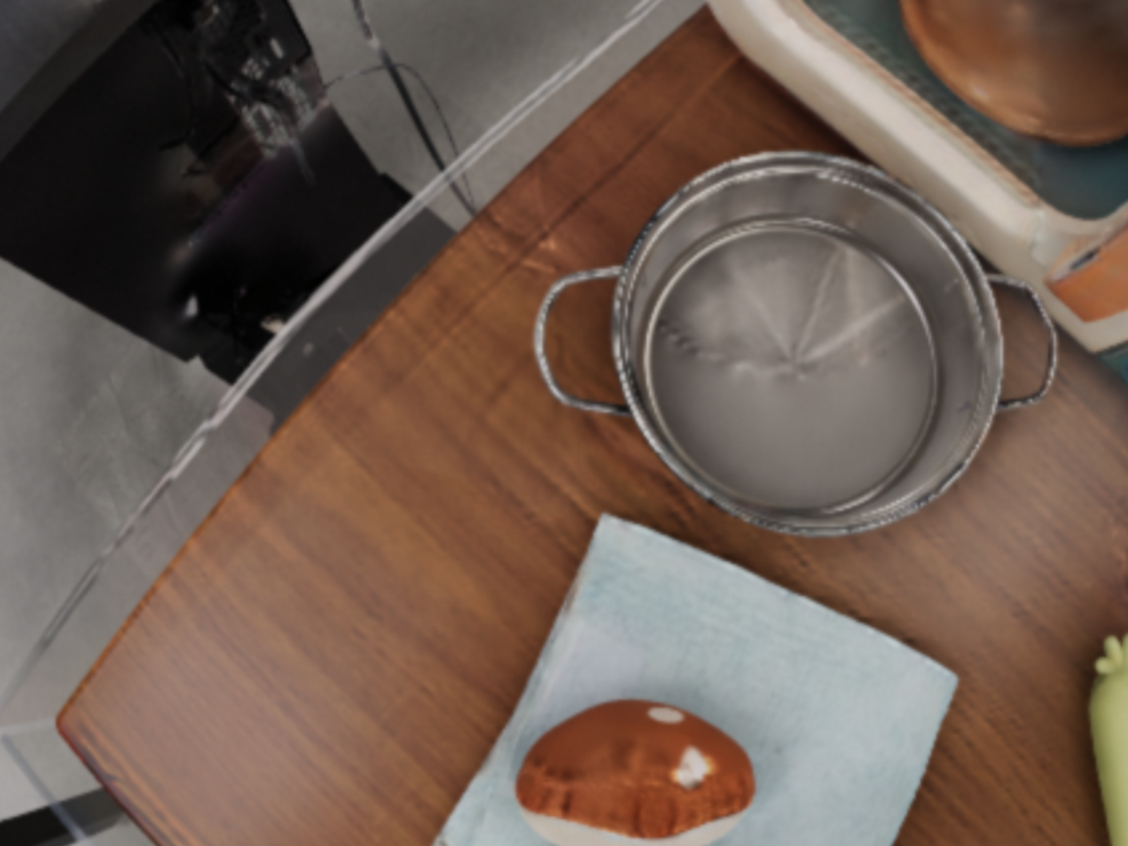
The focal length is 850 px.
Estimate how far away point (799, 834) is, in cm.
20.6
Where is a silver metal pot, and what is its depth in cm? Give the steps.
Location: (796, 360)
Edges: (647, 220), (957, 476)
Span in the image = √((957 - 647)² + (476 - 220)²) = 402 px
Actual span ≈ 10.2 cm
Depth = focal length × actual span / span in the image = 850 × 10.2 / 402 = 21.6 cm
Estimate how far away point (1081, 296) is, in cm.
19.3
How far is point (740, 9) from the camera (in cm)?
22.3
